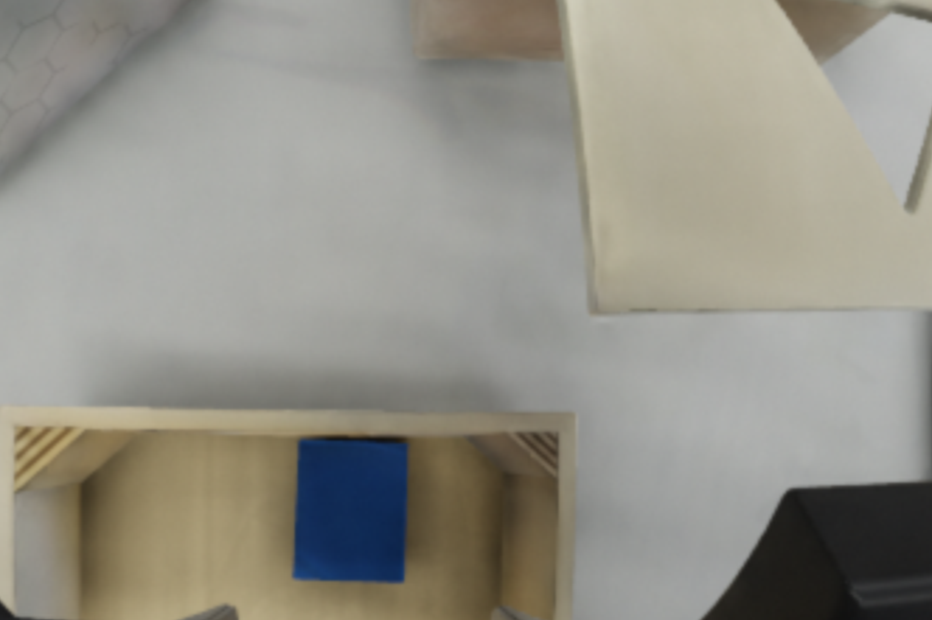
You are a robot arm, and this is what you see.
What width must the gripper clear to close on the blue block near column 360, row 511? Reply in plain English.
Roughly 0.030 m.
Which is farther from the spot the photo was taken from, the blue block near column 360, row 511 or the wooden shape sorter cube? Reply in plain English.
The blue block is deeper.
How far is it from the wooden shape sorter cube near column 669, row 113 over to the blue block near column 360, row 511? Reply in plain English.
I'd say 0.137 m.
